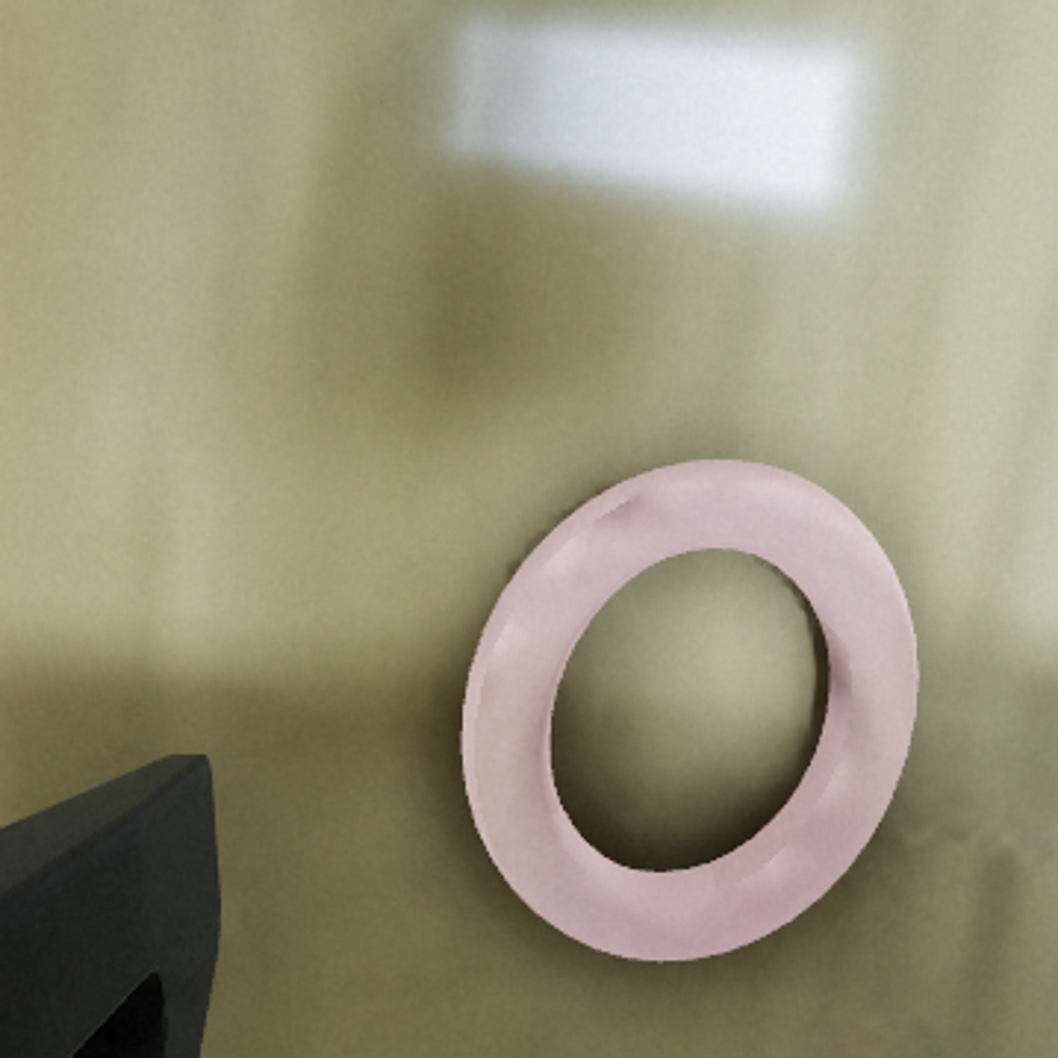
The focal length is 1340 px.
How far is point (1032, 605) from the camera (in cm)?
12.5
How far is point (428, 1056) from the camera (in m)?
0.13
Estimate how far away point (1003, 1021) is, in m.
0.13
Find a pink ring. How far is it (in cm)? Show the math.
Position in the image: (867, 699)
Endpoints: (512, 887), (869, 530)
Span in the image = sqrt((869 - 512)^2 + (887 - 530)^2) = 505 px
Physical span: about 4.4 cm
Depth = focal length * physical span / span in the image = 1340 * 4.4 / 505 = 11.7 cm
